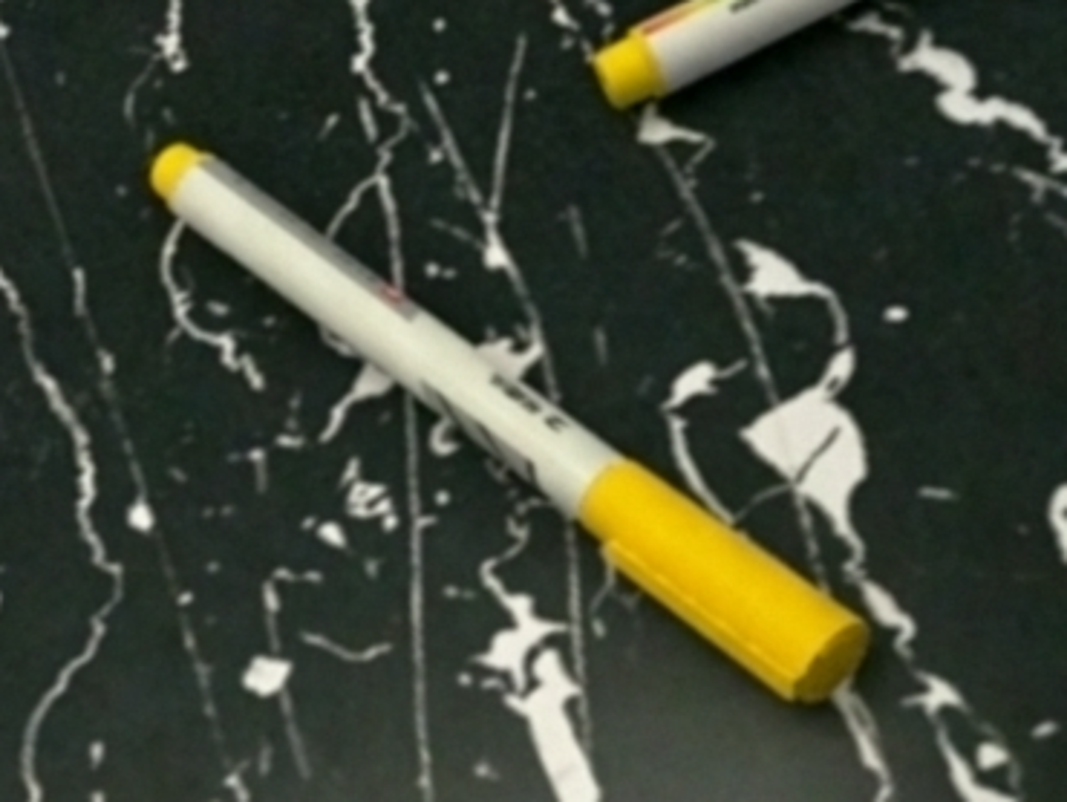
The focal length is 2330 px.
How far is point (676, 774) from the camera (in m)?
0.295
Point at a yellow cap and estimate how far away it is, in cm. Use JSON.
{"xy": [826, 647], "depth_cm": 28.6}
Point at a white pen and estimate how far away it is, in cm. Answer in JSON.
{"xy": [777, 10], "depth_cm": 33.9}
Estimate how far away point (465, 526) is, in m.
0.325
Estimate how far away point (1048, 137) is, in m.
0.322
